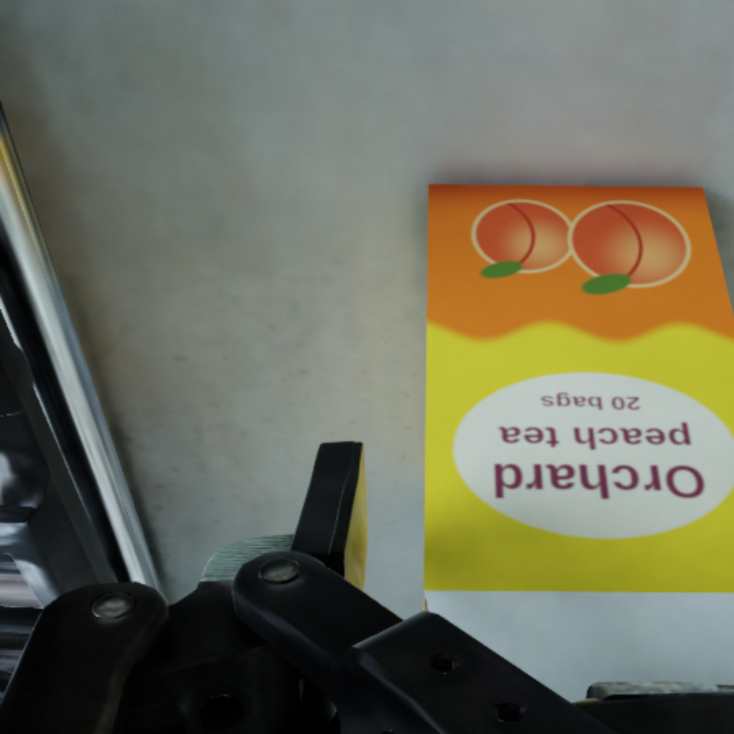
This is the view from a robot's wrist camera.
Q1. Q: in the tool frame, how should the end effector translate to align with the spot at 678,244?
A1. Roughly 2.6 cm to the right and 2.6 cm up.

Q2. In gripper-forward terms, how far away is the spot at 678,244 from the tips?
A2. The spot at 678,244: 5.7 cm.

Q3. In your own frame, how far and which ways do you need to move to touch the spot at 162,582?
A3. Shift 14.9 cm to the left, 15.4 cm down and 19.4 cm forward.

